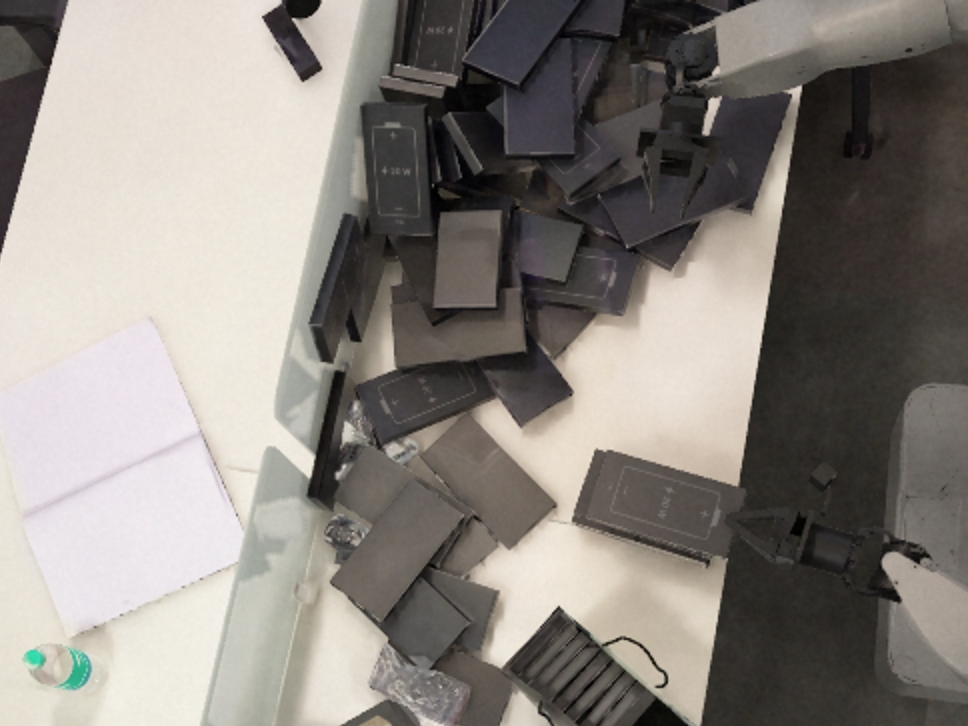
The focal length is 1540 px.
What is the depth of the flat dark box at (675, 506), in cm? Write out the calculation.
Real size ≈ 17.0 cm
Opposite edges: (596, 482), (723, 521)
Size in the image = √((723 − 596)² + (521 − 482)²) = 133 px
Depth = focal length × real size ÷ size in the image = 1540 × 17.0 ÷ 133 = 196.8 cm
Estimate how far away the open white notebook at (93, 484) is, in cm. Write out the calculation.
Real size ≈ 31.1 cm
Opposite edges: (22, 516), (203, 437)
Size in the image = √((203 − 22)² + (516 − 437)²) = 197 px
Depth = focal length × real size ÷ size in the image = 1540 × 31.1 ÷ 197 = 243.1 cm
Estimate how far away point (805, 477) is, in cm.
280.5
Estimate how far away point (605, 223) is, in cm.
221.4
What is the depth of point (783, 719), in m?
2.71
